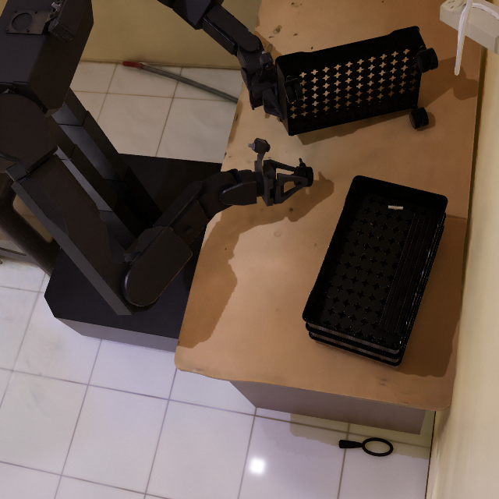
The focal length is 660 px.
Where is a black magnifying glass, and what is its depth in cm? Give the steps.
Location: (342, 445)
Edges: (340, 439), (392, 450)
Span in pixels = √((392 - 340)² + (450 - 439)²) = 53 px
Actual span ≈ 15.4 cm
Depth = focal length × actual span / span in pixels = 660 × 15.4 / 53 = 191.8 cm
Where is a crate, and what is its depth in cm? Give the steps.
Location: (361, 192)
Edges: (329, 245), (424, 277)
Span in pixels = √((424 - 329)² + (277 - 245)²) = 100 px
Actual span ≈ 19.4 cm
Depth = focal length × actual span / span in pixels = 660 × 19.4 / 100 = 128.0 cm
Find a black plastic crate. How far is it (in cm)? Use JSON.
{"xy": [391, 42], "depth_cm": 142.0}
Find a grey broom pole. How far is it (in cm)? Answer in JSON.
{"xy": [125, 64], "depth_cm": 273.2}
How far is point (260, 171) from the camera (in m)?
1.423
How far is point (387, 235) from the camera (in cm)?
133.5
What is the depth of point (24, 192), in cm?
118.0
